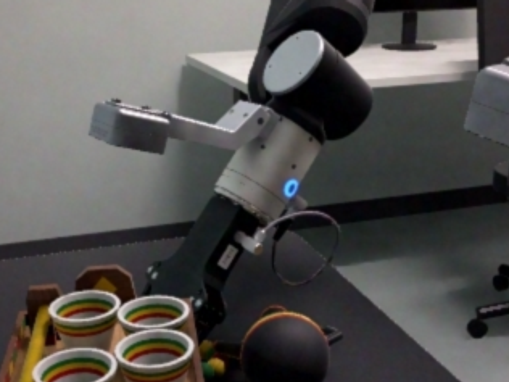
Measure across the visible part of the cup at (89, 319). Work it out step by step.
Real size ≈ 3.5 cm
Edges: (51, 317), (115, 322)
Size in the image = √((115 - 51)² + (322 - 317)²) = 64 px
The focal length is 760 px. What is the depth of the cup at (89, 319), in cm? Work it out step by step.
Distance from the camera = focal length × real size / size in the image = 760 × 3.5 / 64 = 41.6 cm
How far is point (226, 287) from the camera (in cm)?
77.7
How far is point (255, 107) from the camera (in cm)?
57.5
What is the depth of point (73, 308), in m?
0.444
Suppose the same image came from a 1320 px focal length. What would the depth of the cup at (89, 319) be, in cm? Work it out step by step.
Distance from the camera = focal length × real size / size in the image = 1320 × 3.5 / 64 = 72.2 cm
